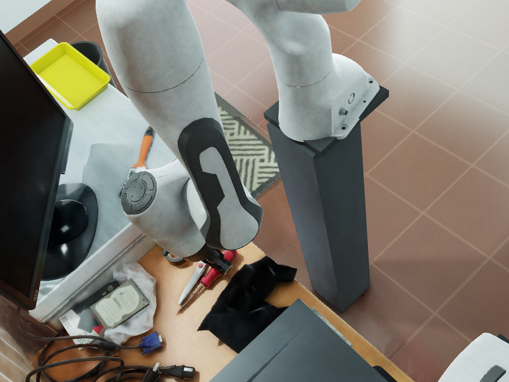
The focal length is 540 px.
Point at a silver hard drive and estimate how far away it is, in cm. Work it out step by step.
Location: (120, 302)
Endpoints: (98, 320), (139, 291)
Apparent size = √((139 − 98)² + (320 − 291)²) = 50 px
Actual size ≈ 9.8 cm
Depth = focal length × actual size ÷ apparent size = 540 × 9.8 ÷ 50 = 105.8 cm
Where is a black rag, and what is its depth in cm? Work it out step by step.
Location: (251, 316)
Endpoints: (224, 343), (279, 264)
Apparent size = √((279 − 224)² + (343 − 264)²) = 96 px
Actual size ≈ 19.3 cm
Depth = focal length × actual size ÷ apparent size = 540 × 19.3 ÷ 96 = 108.6 cm
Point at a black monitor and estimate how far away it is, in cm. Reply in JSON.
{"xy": [6, 224], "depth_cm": 90.7}
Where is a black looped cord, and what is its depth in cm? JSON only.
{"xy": [108, 346], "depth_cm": 103.4}
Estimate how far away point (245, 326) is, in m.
1.008
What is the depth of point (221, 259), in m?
1.044
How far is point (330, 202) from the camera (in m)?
1.265
